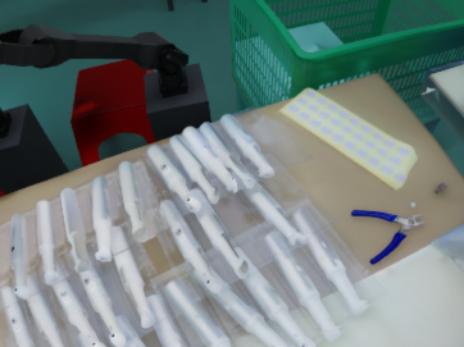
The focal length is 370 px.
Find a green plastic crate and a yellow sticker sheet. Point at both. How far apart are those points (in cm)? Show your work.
Green plastic crate: pixel (292, 58), depth ≈ 86.8 cm
Yellow sticker sheet: pixel (381, 145), depth ≈ 73.3 cm
Difference across the image ≈ 27.1 cm
Depth difference = 86.8 - 73.3 = 13.5 cm
Straight-line distance = sqrt(difference across the image^2 + depth difference^2) = sqrt(27.1^2 + 13.5^2) = 30.3 cm
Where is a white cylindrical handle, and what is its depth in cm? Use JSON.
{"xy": [101, 196], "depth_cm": 59.7}
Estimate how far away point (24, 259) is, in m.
0.512
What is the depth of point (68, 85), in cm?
196.4
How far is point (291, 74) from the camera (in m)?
0.909
